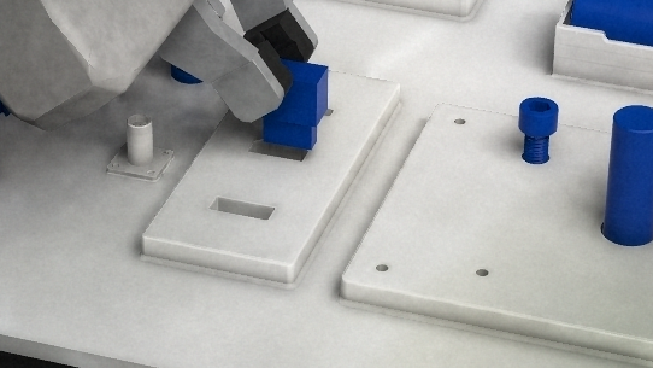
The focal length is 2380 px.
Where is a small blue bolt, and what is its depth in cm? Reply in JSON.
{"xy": [534, 122], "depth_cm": 76.5}
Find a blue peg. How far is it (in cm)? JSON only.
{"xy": [635, 136], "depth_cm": 71.6}
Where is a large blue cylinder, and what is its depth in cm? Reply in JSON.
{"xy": [639, 1], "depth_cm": 82.8}
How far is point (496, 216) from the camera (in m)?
0.75
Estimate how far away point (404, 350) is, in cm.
70.0
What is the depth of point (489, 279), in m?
0.72
